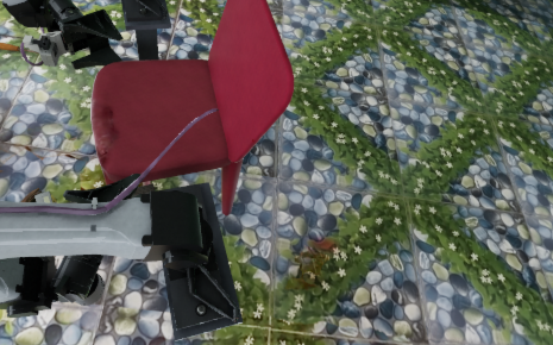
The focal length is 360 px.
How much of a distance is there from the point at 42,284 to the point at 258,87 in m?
0.45

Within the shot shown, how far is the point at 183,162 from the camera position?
674 mm

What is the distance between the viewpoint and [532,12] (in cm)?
184.6

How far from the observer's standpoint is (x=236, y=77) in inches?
25.96

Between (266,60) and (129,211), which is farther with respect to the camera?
(266,60)

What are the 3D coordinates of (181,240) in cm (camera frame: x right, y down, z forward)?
(-11.1, 7.7, 40.0)

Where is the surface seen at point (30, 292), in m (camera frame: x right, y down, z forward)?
(-0.364, 0.174, 0.495)

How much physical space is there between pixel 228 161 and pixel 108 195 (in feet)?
0.79

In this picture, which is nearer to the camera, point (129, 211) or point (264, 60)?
point (129, 211)

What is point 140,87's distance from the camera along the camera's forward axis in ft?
2.42

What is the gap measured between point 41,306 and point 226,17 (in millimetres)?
592

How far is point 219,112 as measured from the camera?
0.74 metres

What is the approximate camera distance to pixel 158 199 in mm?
410

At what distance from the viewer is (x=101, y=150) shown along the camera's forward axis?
64.8 cm

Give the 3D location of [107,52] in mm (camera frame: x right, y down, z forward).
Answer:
(-416, -292, 825)

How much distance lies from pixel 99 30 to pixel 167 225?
56.6 centimetres

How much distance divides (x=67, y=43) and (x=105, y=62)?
0.09m

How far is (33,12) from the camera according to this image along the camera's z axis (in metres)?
0.75

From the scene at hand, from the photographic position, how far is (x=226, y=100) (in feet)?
2.32

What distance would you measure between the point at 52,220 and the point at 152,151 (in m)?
0.34
